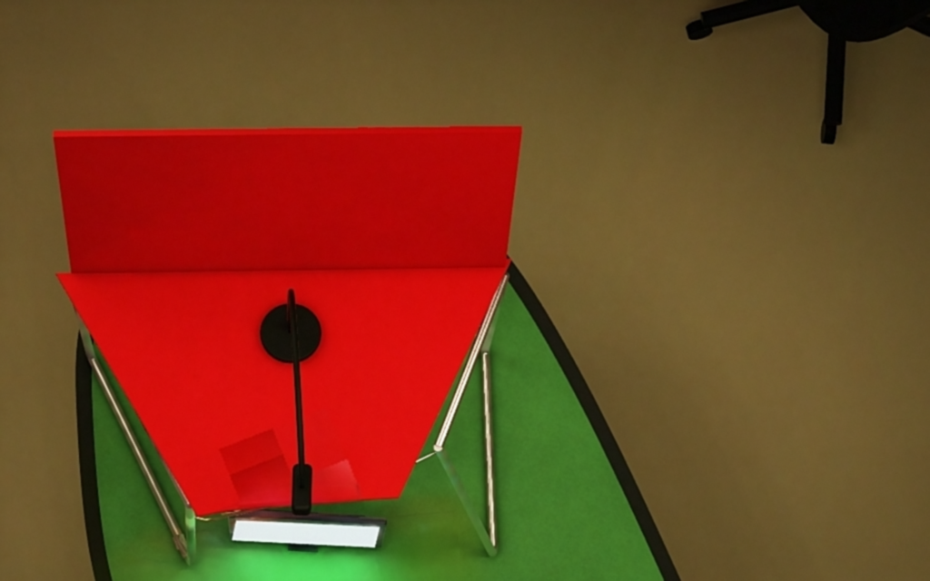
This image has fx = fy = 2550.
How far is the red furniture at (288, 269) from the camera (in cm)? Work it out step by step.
Real size ≈ 58.5 cm
Edges: (287, 128), (291, 512)
Size in pixels = √((291 - 287)² + (512 - 128)²) = 384 px
Distance from the camera = focal length · real size / size in pixels = 2550 · 58.5 / 384 = 388.5 cm
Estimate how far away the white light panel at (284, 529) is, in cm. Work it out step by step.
Real size ≈ 26.8 cm
Edges: (228, 526), (383, 536)
Size in pixels = √((383 - 228)² + (536 - 526)²) = 155 px
Distance from the camera = focal length · real size / size in pixels = 2550 · 26.8 / 155 = 440.9 cm
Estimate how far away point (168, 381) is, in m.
4.111
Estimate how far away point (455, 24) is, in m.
5.634
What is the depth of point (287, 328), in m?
4.136
